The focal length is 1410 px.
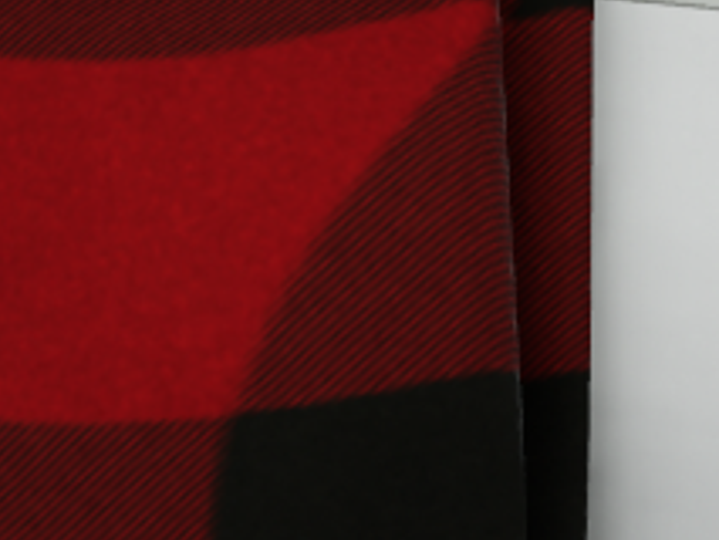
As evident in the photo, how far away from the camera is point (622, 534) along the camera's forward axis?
0.161 metres

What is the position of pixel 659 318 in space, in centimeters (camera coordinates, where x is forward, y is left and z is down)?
(16.6, -3.6, 0.6)

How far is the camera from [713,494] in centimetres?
16.0

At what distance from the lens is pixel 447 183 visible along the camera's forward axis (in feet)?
0.498

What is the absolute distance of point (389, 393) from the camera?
0.150 meters

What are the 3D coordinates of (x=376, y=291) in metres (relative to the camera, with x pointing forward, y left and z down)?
(0.151, -0.002, 0.002)

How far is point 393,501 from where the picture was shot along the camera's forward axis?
0.481ft

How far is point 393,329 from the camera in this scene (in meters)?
0.150

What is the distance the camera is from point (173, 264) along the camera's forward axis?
6.14 inches

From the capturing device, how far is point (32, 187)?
0.533 ft

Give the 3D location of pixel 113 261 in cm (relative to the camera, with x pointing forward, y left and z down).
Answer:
(15.8, 2.7, -0.1)

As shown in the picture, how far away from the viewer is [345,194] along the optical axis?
0.498 feet

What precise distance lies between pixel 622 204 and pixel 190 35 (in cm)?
5.4

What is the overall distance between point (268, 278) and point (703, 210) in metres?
0.054
